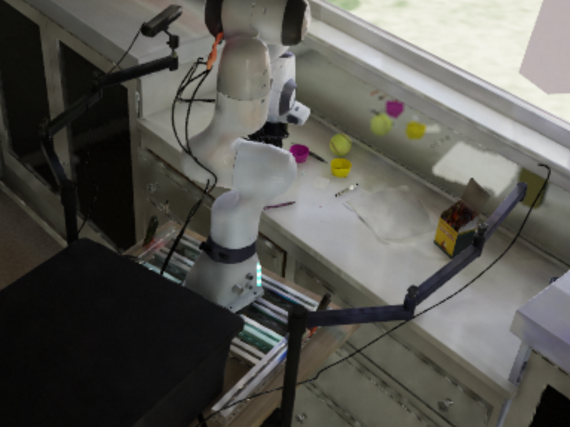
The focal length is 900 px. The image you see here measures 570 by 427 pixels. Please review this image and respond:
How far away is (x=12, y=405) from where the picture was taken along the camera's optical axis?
5.176ft

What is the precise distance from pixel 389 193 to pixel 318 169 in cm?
21.8

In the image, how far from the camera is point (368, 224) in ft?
7.87

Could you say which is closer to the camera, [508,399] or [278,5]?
[278,5]

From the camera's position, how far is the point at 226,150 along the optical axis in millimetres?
1905

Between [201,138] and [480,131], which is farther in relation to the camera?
[480,131]

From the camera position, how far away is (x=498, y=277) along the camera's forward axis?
2269 millimetres

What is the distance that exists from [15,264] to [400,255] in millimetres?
1753

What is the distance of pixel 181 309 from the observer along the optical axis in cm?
184.5

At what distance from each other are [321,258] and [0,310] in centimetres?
84.0

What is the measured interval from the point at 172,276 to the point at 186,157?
1.363ft

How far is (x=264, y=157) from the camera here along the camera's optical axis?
75.65 inches

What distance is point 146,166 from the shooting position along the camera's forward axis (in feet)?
9.10

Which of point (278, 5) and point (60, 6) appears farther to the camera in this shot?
point (60, 6)

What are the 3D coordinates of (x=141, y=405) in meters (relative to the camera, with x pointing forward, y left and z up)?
(1.614, 0.259, -0.347)

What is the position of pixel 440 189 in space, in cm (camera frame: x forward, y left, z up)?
(253.2, -42.7, 6.7)

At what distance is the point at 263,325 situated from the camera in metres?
2.13
